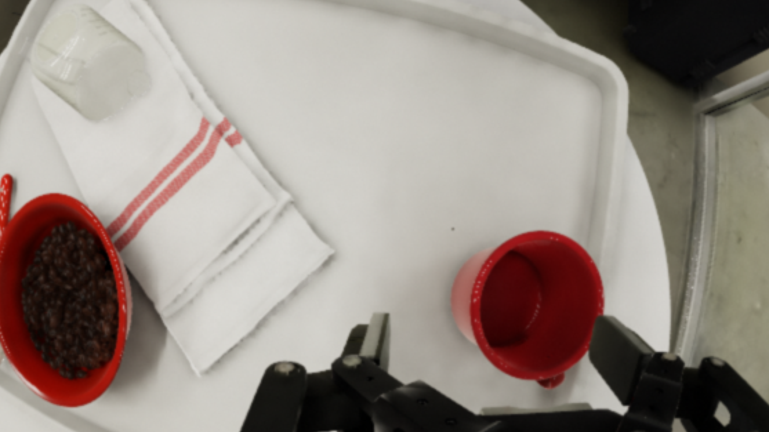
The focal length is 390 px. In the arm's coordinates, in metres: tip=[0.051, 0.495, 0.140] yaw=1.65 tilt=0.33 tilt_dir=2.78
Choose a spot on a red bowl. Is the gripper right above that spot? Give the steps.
Red bowl: pixel (61, 376)
Going straight down, the gripper lands at: (432, 298)
Offset right in the image ≈ -0.306 m
Offset up in the image ≈ -0.081 m
Image right, in the arm's axes = (cos(yaw), sin(yaw)) = (cos(1.65), sin(1.65)) = (-0.079, 0.997)
Image up, in the arm's axes = (-sin(yaw), cos(yaw)) = (-0.997, -0.079)
Move = offset right · image right + offset up · image up = -0.306 · (-0.079, 0.997) + (-0.081) · (-0.997, -0.079) = (0.105, -0.299) m
Target = tip + move = (0.051, 0.495) + (0.105, -0.299) = (0.156, 0.196) m
Length of the move = √(0.105² + (-0.299)²) = 0.317 m
Lined up (within 0.02 m)? 0.317 ≥ 0.02, so no
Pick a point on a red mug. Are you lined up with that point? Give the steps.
Red mug: pixel (539, 336)
Going straight down, the gripper lands at: (432, 298)
Offset right in the image ≈ 0.080 m
Offset up in the image ≈ -0.027 m
Image right, in the arm's axes = (cos(yaw), sin(yaw)) = (cos(1.65), sin(1.65)) = (-0.079, 0.997)
Image up, in the arm's axes = (-sin(yaw), cos(yaw)) = (-0.997, -0.079)
Move = offset right · image right + offset up · image up = 0.080 · (-0.079, 0.997) + (-0.027) · (-0.997, -0.079) = (0.021, 0.082) m
Target = tip + move = (0.051, 0.495) + (0.021, 0.082) = (0.072, 0.577) m
Length of the move = √(0.021² + 0.082²) = 0.085 m
Lined up (within 0.02 m)? 0.085 ≥ 0.02, so no
